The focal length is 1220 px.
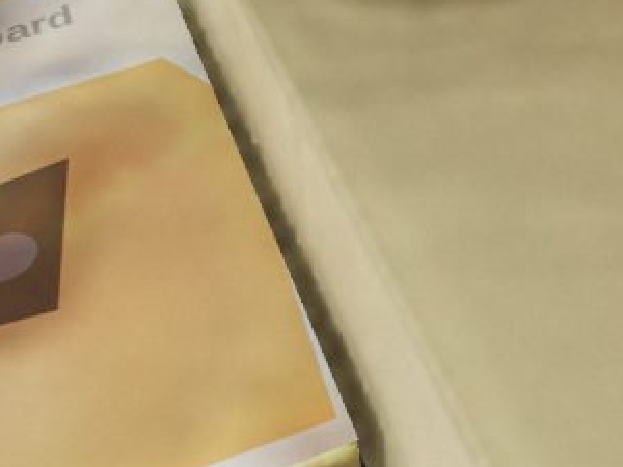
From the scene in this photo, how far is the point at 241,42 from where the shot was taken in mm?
192

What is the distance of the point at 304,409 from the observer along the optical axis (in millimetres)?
166

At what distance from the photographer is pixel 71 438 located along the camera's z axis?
0.166 m

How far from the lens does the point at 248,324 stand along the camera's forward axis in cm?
17.8

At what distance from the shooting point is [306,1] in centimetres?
17.8

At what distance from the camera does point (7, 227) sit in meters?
0.198

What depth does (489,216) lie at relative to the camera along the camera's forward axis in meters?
0.143

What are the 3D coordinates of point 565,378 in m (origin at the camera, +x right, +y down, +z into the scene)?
(0.026, 0.015, 0.126)

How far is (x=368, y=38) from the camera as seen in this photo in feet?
0.558

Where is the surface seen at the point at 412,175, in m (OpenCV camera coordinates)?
(0.012, -0.007, 0.150)

